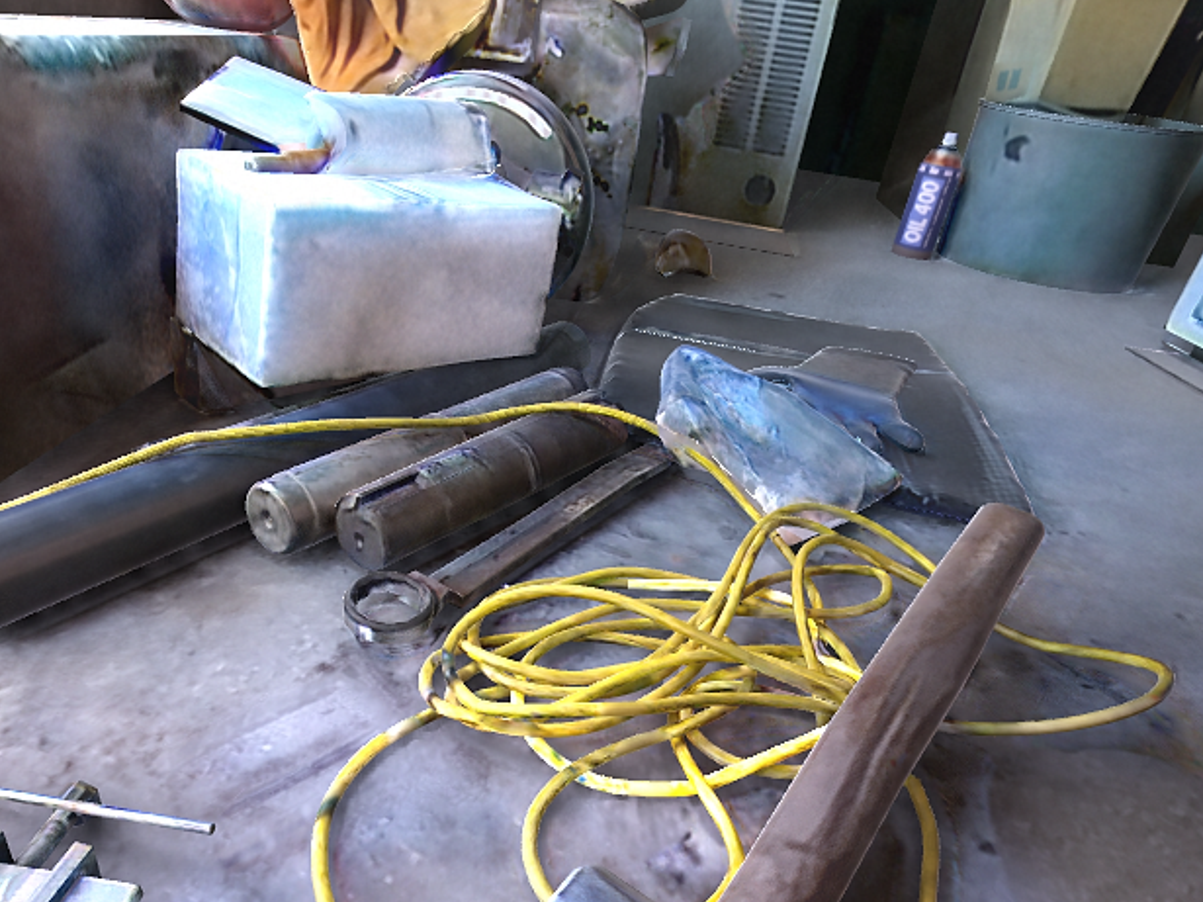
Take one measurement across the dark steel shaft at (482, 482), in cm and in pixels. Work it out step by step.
Actual size: about 4.6 cm
Opposite edges: (463, 442), (496, 510)
Apparent size = sqrt((496 - 463)^2 + (510 - 442)^2) = 76 px
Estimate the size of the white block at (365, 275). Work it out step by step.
Actual size: about 26.6 cm
Opposite edges: (176, 264), (549, 286)
Apparent size = sqrt((549 - 176)^2 + (286 - 264)^2) = 374 px
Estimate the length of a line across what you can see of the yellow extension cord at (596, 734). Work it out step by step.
Actual size: about 15.2 cm
Opposite edges: (448, 636), (735, 827)
Apparent size = sqrt((735 - 448)^2 + (827 - 636)^2) = 345 px
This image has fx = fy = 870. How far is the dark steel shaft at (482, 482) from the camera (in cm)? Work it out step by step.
Depth = focal length * actual size / apparent size = 870 * 4.6 / 76 = 52.7 cm
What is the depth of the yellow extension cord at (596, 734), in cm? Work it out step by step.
Depth = focal length * actual size / apparent size = 870 * 15.2 / 345 = 38.3 cm
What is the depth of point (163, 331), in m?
0.678
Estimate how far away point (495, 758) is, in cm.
37.5
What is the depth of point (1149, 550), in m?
0.613
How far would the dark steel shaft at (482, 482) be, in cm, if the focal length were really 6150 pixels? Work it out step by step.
Depth = focal length * actual size / apparent size = 6150 * 4.6 / 76 = 372.2 cm
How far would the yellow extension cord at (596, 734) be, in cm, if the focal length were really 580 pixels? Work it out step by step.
Depth = focal length * actual size / apparent size = 580 * 15.2 / 345 = 25.6 cm
